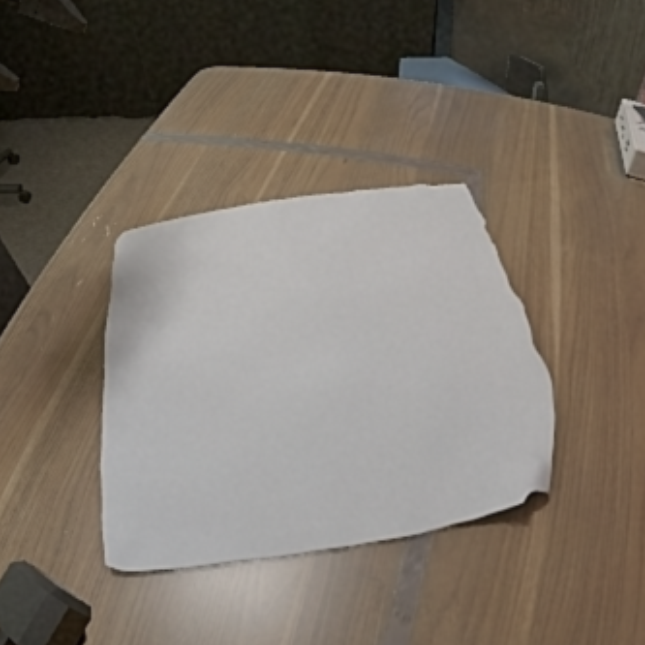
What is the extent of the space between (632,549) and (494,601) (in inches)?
4.95

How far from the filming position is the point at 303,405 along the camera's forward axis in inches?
19.07

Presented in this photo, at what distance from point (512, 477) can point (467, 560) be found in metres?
0.074

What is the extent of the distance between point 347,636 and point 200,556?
0.128 meters

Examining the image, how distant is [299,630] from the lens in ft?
1.227

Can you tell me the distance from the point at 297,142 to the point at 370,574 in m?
0.544

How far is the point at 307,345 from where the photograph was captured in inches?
20.73

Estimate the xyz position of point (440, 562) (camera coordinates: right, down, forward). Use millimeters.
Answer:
(90, 179, 400)

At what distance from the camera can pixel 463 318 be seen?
1.764ft

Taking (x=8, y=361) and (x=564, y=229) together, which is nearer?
(x=8, y=361)

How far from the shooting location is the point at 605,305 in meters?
0.544

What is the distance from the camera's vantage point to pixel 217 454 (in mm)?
464

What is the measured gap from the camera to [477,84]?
176.8 cm

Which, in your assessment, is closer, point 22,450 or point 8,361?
point 22,450

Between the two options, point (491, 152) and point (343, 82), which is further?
point (343, 82)

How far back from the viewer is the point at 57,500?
17.48 inches

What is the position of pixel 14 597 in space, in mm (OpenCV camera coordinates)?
(-164, 142, 249)

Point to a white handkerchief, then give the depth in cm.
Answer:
(283,396), 49.2 cm
